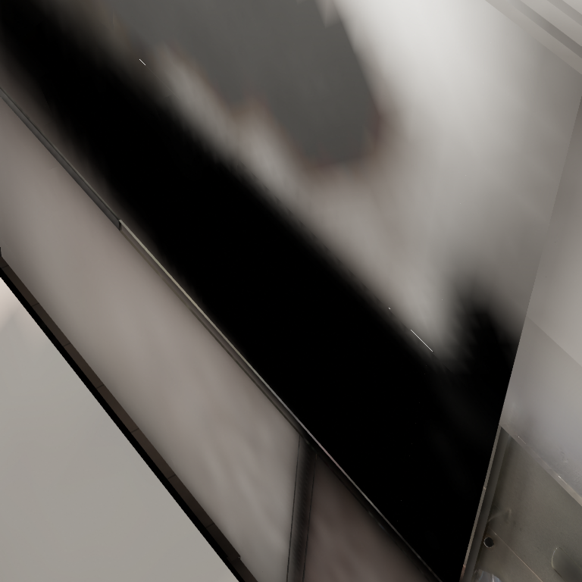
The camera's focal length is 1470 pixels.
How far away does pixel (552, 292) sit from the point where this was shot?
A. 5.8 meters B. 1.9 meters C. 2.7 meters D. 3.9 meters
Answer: C. 2.7 meters
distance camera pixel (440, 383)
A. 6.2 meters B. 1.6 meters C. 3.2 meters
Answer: C. 3.2 meters
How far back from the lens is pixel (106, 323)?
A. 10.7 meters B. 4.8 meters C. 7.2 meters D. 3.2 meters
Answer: B. 4.8 meters
